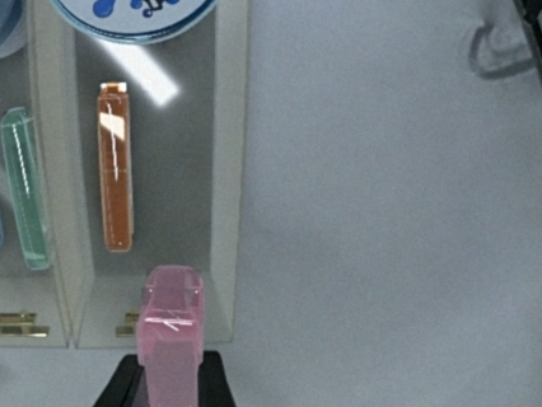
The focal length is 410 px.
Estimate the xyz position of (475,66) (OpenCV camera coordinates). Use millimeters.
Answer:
(140, -93, 245)

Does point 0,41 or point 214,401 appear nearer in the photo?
point 214,401

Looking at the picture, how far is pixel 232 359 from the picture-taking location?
11.22 inches

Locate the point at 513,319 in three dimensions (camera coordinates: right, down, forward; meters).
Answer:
(0.259, 0.113, 0.367)

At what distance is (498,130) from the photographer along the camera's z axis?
269mm

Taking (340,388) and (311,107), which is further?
(340,388)

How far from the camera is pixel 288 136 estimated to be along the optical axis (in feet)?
0.756

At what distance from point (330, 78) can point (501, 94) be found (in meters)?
0.139

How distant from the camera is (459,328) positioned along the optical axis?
0.344m

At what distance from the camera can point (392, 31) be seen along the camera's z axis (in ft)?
0.728

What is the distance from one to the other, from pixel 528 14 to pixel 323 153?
0.563 ft

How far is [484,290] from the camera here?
0.332m

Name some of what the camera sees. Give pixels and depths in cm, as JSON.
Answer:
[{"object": "translucent orange case", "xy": [113, 116], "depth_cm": 17.6}]

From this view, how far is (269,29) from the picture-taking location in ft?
0.672

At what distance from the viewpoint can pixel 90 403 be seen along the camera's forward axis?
27.1 centimetres

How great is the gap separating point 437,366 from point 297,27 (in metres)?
0.329

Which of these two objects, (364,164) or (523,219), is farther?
(523,219)

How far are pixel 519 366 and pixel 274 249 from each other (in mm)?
388
